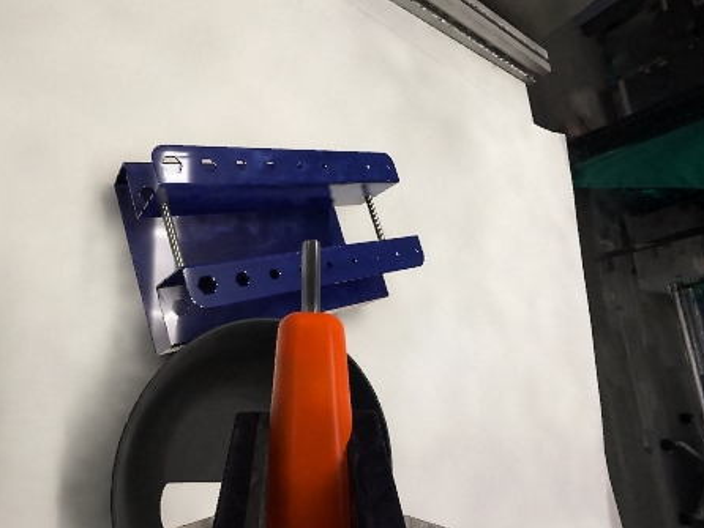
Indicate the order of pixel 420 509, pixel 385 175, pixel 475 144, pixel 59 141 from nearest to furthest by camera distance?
pixel 59 141 → pixel 385 175 → pixel 420 509 → pixel 475 144

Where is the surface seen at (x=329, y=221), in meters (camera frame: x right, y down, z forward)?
(-0.022, -0.037, 0.407)

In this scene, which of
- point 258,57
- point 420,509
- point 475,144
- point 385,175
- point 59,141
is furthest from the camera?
point 475,144

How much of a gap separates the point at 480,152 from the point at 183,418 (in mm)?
498

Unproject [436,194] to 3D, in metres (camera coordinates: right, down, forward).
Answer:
(0.091, -0.076, 0.525)

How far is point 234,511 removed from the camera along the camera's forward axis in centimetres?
6.6

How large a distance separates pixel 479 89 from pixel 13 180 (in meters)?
0.581

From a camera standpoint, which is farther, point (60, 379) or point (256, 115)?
point (256, 115)

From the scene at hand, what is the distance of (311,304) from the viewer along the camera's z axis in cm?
9.8

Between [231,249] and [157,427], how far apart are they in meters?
0.140

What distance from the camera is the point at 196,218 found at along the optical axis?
0.323 metres

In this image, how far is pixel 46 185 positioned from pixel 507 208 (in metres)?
0.522

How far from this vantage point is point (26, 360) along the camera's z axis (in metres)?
0.229

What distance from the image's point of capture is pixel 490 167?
616mm

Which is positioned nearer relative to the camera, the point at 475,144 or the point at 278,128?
the point at 278,128

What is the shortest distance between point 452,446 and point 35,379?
0.352 metres

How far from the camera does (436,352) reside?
44.7cm

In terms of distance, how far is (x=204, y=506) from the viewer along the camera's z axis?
259 millimetres

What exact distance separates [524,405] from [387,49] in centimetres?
43.5

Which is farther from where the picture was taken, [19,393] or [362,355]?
[362,355]

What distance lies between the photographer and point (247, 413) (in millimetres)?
87

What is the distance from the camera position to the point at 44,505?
210mm

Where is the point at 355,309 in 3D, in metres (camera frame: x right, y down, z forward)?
(0.002, 0.042, 0.398)
